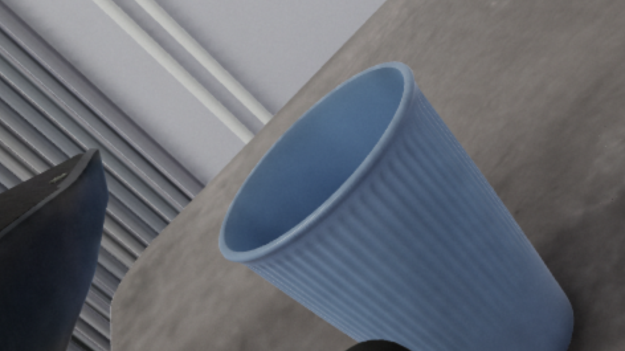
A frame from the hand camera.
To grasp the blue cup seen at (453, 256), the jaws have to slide right.
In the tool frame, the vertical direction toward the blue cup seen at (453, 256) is down.
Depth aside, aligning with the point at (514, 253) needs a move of 1.8 in right and 3.3 in down.
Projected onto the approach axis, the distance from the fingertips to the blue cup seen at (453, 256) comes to 3.0 in.
